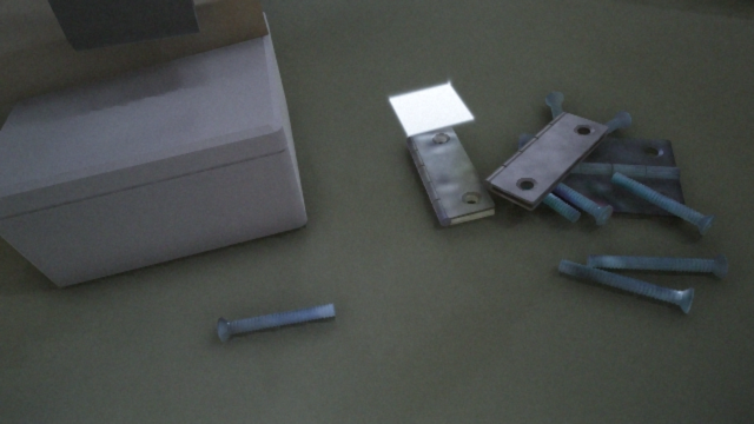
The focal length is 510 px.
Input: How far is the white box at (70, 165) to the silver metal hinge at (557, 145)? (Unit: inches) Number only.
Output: 5.8
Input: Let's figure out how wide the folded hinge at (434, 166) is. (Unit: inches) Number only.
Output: 0.7
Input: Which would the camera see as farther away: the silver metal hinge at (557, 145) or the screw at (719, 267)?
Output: silver metal hinge
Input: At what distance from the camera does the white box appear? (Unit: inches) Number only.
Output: 5.5
